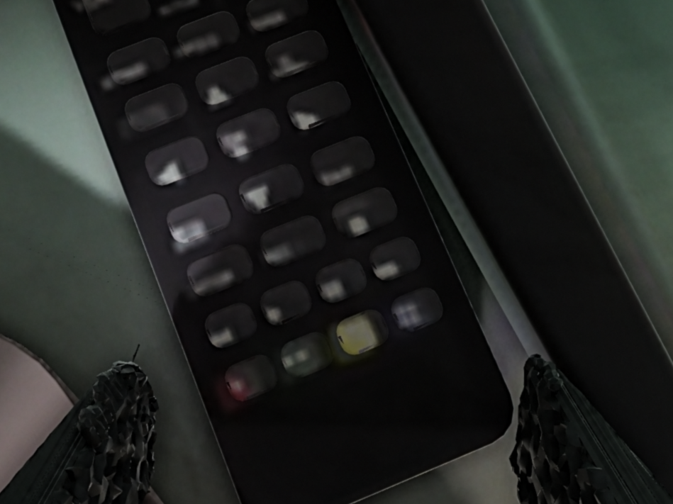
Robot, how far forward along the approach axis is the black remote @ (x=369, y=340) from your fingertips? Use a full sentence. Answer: Along the tool axis, the black remote @ (x=369, y=340) sits beyond the tool tip by 1.0 cm.
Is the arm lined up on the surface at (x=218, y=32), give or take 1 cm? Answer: nope
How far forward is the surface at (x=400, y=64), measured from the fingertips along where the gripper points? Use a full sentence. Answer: Only counting the approach direction, the surface at (x=400, y=64) is forward of the fingertip plane by 4.3 cm.
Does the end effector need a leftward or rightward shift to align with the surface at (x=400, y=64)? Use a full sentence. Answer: Relative to the gripper, the surface at (x=400, y=64) is on the right.
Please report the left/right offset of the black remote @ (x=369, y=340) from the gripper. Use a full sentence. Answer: The side offset from the fingertips to the black remote @ (x=369, y=340) works out to 0.6 cm to the right.
